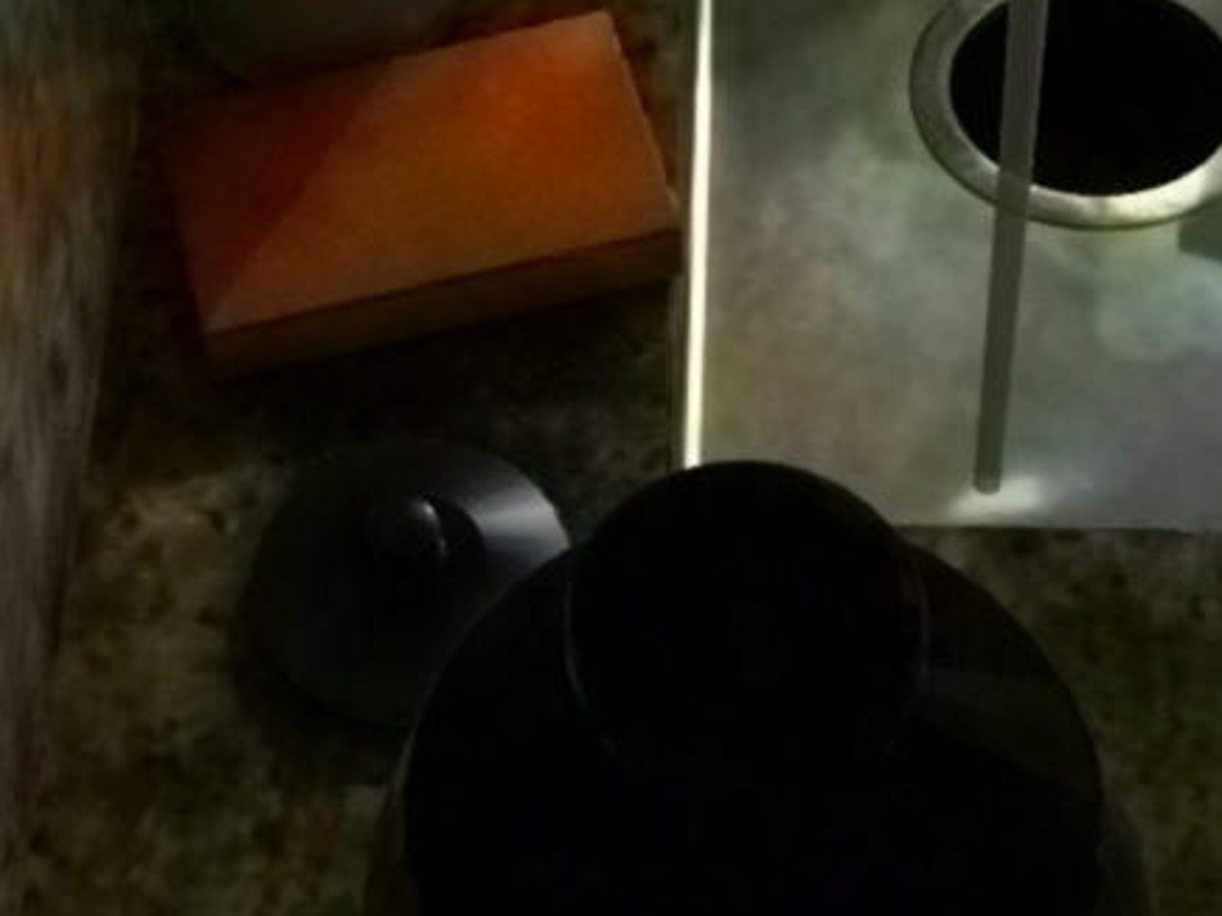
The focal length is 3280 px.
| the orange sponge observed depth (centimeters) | 74.0 |
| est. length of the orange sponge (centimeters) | 10.9 |
